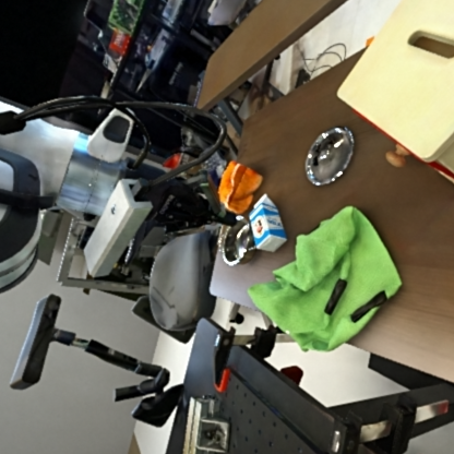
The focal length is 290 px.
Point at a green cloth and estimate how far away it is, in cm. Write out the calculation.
Position in the image: (330, 258)
Opposite edges: (282, 330), (377, 233)
Span in the image = √((377 − 282)² + (330 − 233)²) = 136 px
Physical span ≈ 18.8 cm
Depth = focal length × physical span ÷ span in the image = 290 × 18.8 ÷ 136 = 40.1 cm
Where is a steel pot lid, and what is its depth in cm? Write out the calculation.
Position in the image: (331, 145)
Opposite edges: (315, 183), (343, 127)
Span in the image = √((343 − 315)² + (183 − 127)²) = 63 px
Physical span ≈ 9.6 cm
Depth = focal length × physical span ÷ span in the image = 290 × 9.6 ÷ 63 = 44.2 cm
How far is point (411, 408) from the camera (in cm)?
35.1
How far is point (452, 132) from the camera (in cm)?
20.8
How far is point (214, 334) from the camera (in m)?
0.591
